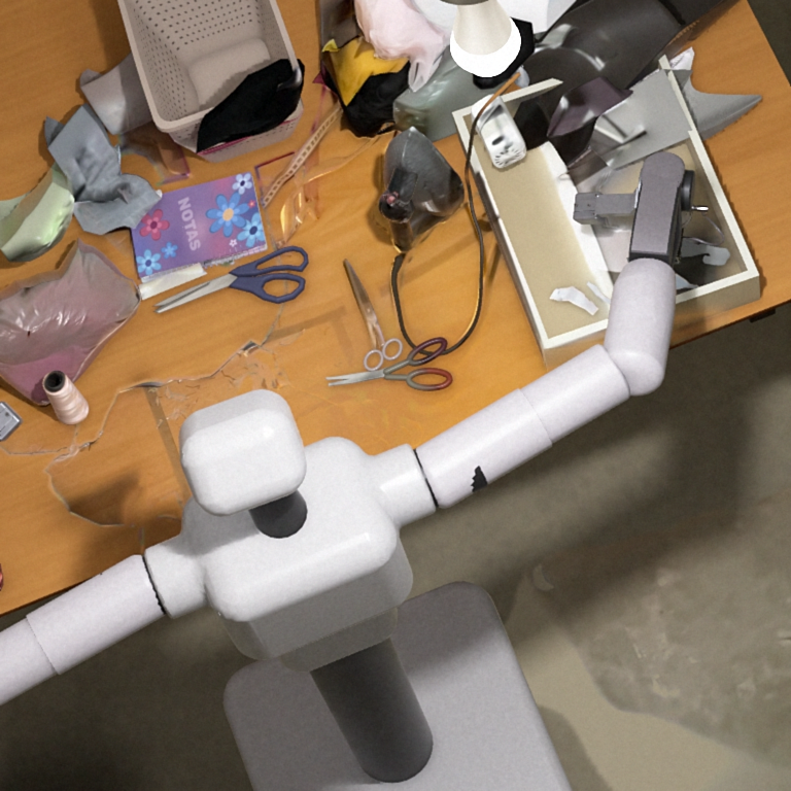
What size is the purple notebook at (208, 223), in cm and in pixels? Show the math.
Physical size: about 20.6 cm
Edge pixels: (136, 253), (258, 204)
Size in pixels = sqrt((258 - 136)^2 + (253 - 204)^2) = 131 px
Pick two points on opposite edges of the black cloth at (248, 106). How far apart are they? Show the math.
Physical size: about 8.1 cm
Edge pixels: (238, 85), (262, 133)
Size in pixels = sqrt((262 - 238)^2 + (133 - 85)^2) = 54 px
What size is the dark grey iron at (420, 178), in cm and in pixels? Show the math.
Physical size: about 12.7 cm
Edge pixels: (380, 212), (445, 158)
Size in pixels = sqrt((445 - 380)^2 + (212 - 158)^2) = 85 px
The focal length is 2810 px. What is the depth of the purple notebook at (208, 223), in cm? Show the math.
Depth = focal length * physical size / size in pixels = 2810 * 20.6 / 131 = 441.9 cm
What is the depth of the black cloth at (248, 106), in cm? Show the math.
Depth = focal length * physical size / size in pixels = 2810 * 8.1 / 54 = 421.5 cm
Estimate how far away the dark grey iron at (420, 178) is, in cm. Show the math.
Depth = focal length * physical size / size in pixels = 2810 * 12.7 / 85 = 419.8 cm
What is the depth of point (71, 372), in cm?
429.0
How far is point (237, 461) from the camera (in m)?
3.481
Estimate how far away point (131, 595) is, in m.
3.662
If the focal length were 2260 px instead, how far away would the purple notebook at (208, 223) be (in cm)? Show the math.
Depth = focal length * physical size / size in pixels = 2260 * 20.6 / 131 = 355.4 cm
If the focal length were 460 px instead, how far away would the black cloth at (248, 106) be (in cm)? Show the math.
Depth = focal length * physical size / size in pixels = 460 * 8.1 / 54 = 69.0 cm
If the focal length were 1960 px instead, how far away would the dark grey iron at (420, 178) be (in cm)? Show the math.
Depth = focal length * physical size / size in pixels = 1960 * 12.7 / 85 = 292.8 cm
